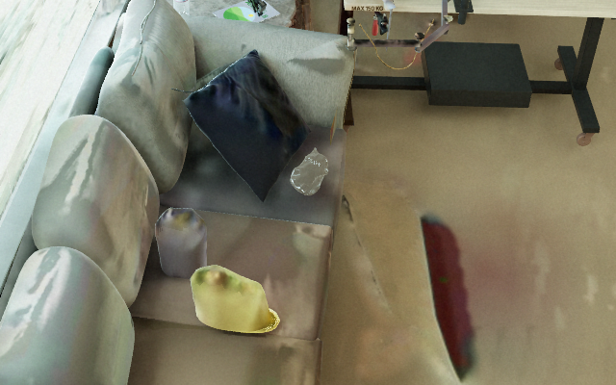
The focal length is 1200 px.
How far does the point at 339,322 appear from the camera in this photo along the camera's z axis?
4.43 m

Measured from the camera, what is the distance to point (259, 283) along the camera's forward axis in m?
3.93

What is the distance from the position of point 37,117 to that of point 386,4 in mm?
1419

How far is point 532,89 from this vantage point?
532.9 cm

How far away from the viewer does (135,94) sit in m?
4.00

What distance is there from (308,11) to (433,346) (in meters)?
1.88

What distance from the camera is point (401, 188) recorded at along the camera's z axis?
497.3 cm

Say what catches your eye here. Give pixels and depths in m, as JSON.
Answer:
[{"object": "dark pillow", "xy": [255, 112], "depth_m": 4.255}, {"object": "grey rounded block", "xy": [173, 240], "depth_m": 3.817}, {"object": "clear bag", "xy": [312, 177], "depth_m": 4.271}]

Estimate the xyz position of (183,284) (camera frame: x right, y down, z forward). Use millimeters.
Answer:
(-407, 301, 3916)

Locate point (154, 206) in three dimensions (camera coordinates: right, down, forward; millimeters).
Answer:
(-510, 46, 3979)

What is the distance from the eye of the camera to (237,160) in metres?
4.17

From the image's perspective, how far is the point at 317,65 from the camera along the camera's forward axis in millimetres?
4473

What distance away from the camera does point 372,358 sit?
432.4cm

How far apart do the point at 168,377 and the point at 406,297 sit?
1206 millimetres

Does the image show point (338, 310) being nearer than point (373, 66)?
Yes

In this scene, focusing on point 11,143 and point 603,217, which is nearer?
point 11,143

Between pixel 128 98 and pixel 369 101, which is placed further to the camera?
pixel 369 101

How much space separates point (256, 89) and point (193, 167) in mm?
362
